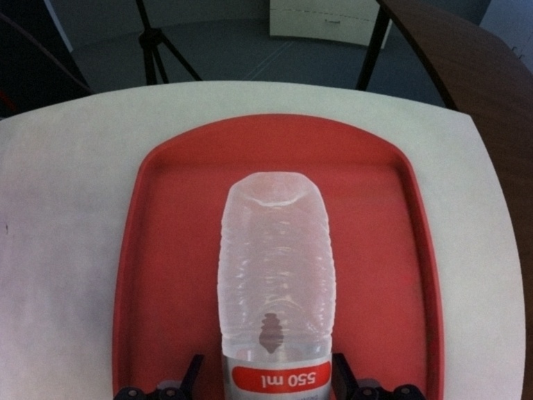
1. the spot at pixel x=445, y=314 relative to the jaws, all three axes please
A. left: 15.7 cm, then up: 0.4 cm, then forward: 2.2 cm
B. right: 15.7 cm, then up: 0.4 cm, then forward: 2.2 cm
B
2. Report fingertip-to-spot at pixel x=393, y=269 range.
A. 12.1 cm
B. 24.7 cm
A
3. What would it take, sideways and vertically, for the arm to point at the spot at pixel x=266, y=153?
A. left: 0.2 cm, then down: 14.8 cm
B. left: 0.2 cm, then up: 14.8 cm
B
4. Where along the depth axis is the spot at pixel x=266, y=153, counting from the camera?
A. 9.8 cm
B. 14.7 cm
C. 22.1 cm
C
